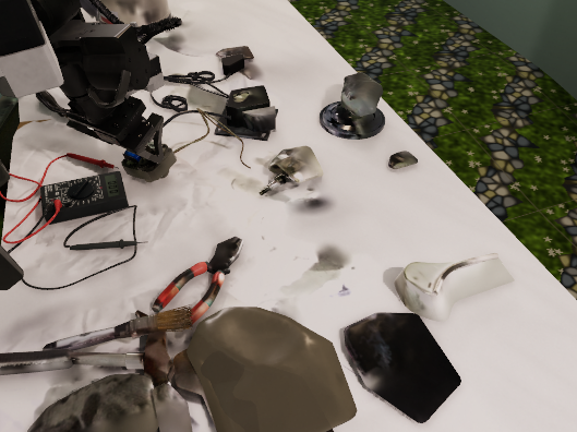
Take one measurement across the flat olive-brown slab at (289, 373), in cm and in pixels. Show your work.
Actual size ~ 15.9 cm
Endpoints: (206, 405), (338, 356)
Size in the image = sqrt((338 - 206)**2 + (405 - 356)**2) = 141 px
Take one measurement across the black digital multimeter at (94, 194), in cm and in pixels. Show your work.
Actual size ~ 12.1 cm
Endpoints: (41, 206), (124, 188)
Size in the image = sqrt((124 - 41)**2 + (206 - 188)**2) = 85 px
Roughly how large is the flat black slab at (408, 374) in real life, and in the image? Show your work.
Actual size ~ 14.2 cm
Endpoints: (369, 315), (434, 412)
Size in the image = sqrt((434 - 369)**2 + (412 - 315)**2) = 117 px
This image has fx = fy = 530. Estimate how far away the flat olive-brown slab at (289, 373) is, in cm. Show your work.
Depth = focal length * actual size / size in the image = 530 * 15.9 / 141 = 59.8 cm
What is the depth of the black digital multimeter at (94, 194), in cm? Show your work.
Depth = focal length * actual size / size in the image = 530 * 12.1 / 85 = 75.4 cm
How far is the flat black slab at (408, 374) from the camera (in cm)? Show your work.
Depth = focal length * actual size / size in the image = 530 * 14.2 / 117 = 64.3 cm
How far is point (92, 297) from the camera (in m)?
0.700
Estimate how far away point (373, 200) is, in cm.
84.0
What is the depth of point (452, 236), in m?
0.789
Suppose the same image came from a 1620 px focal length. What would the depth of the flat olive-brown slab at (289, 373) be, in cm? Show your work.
Depth = focal length * actual size / size in the image = 1620 * 15.9 / 141 = 182.7 cm
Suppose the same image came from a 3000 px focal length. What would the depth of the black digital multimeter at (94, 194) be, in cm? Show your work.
Depth = focal length * actual size / size in the image = 3000 * 12.1 / 85 = 427.1 cm
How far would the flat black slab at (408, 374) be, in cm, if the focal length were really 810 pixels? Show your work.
Depth = focal length * actual size / size in the image = 810 * 14.2 / 117 = 98.3 cm
